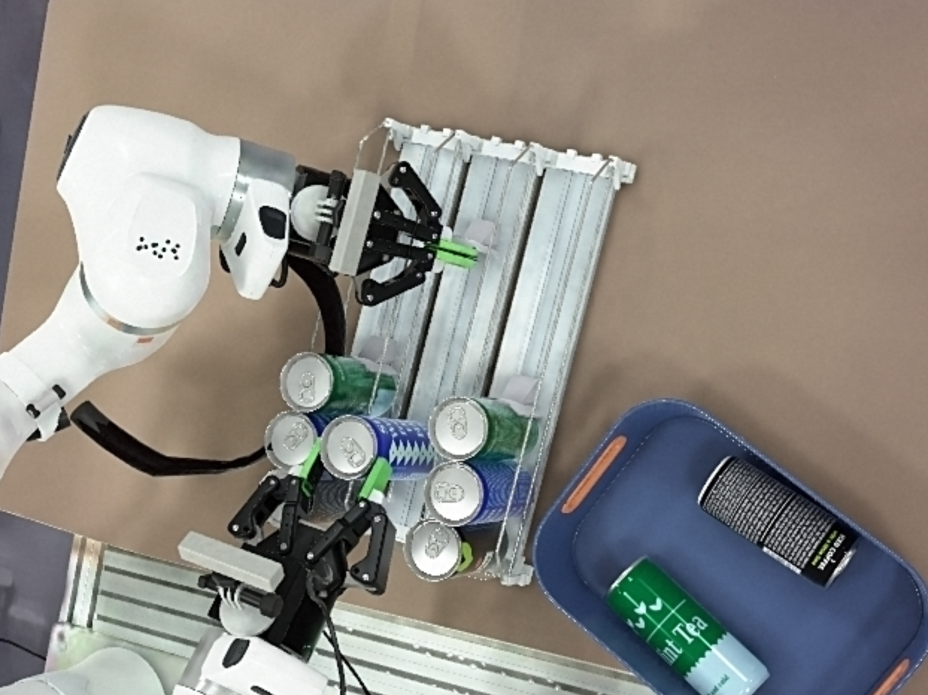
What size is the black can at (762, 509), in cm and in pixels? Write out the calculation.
Real span ≈ 12.0 cm
Endpoints: (710, 475), (846, 565)
Apparent span = √((846 - 710)² + (565 - 475)²) = 163 px
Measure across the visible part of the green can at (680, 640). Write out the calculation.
Real span ≈ 5.3 cm
Endpoints: (664, 658), (708, 611)
Apparent span = √((708 - 664)² + (658 - 611)²) = 64 px
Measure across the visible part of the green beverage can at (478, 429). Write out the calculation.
Real span ≈ 5.1 cm
Endpoints: (478, 398), (478, 460)
Apparent span = 460 - 398 = 62 px
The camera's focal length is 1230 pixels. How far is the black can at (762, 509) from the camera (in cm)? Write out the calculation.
Depth = focal length × real span / apparent span = 1230 × 12.0 / 163 = 90.6 cm
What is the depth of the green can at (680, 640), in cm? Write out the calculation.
Depth = focal length × real span / apparent span = 1230 × 5.3 / 64 = 101.9 cm
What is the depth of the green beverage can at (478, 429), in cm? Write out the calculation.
Depth = focal length × real span / apparent span = 1230 × 5.1 / 62 = 101.2 cm
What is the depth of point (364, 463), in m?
0.998
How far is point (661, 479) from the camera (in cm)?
105.5
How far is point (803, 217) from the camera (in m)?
1.029
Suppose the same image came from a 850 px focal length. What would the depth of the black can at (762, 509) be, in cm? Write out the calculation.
Depth = focal length × real span / apparent span = 850 × 12.0 / 163 = 62.6 cm
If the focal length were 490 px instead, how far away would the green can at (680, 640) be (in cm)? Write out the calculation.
Depth = focal length × real span / apparent span = 490 × 5.3 / 64 = 40.6 cm
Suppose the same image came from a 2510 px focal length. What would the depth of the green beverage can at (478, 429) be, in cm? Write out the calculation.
Depth = focal length × real span / apparent span = 2510 × 5.1 / 62 = 206.5 cm
